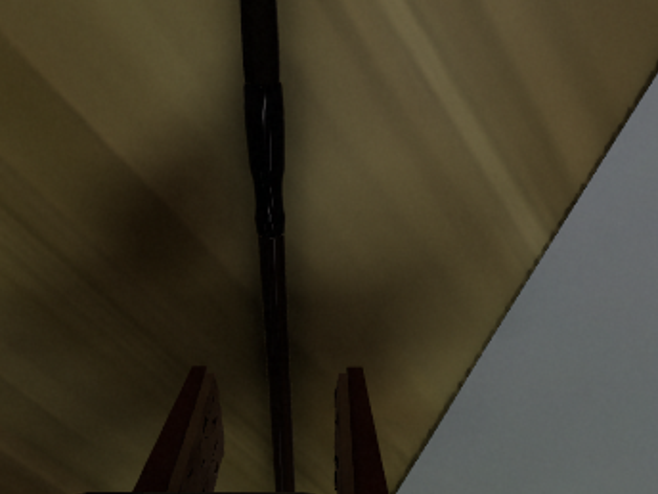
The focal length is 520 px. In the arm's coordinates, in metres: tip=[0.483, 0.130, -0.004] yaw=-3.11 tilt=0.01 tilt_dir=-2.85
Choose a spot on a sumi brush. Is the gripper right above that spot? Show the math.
Sumi brush: at (253, 14)
Where the gripper would land: (289, 308)
Gap right in the image ≈ -0.005 m
Gap up in the image ≈ 0.080 m
Image right, in the arm's axes = (cos(yaw), sin(yaw)) = (cos(-3.11), sin(-3.11)) = (-1.000, -0.032)
Image up, in the arm's axes = (-sin(yaw), cos(yaw)) = (0.032, -1.000)
Move = gap right × image right + gap up × image up = -0.005 × (-1.000, -0.032) + 0.080 × (0.032, -1.000) = (0.008, -0.080) m
Goal = tip + move = (0.483, 0.130) + (0.008, -0.080) = (0.491, 0.050) m
Length of the move = √(0.008² + (-0.080)²) = 0.080 m
Lined up (within 0.02 m)? 0.080 ≥ 0.02, so no
